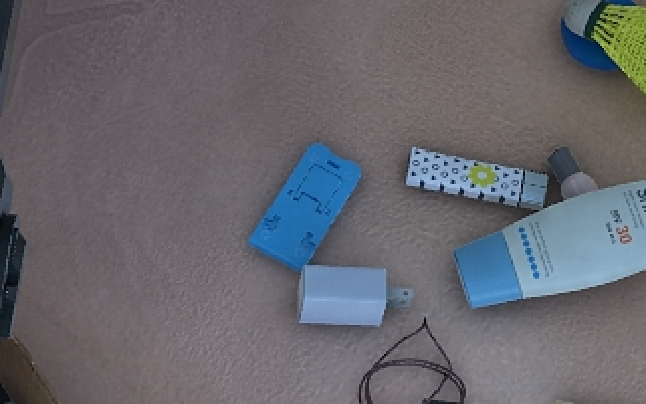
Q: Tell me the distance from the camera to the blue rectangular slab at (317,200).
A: 1.45 meters
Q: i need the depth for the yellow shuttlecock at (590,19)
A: 1.48 meters
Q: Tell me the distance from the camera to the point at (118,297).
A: 1.41 meters
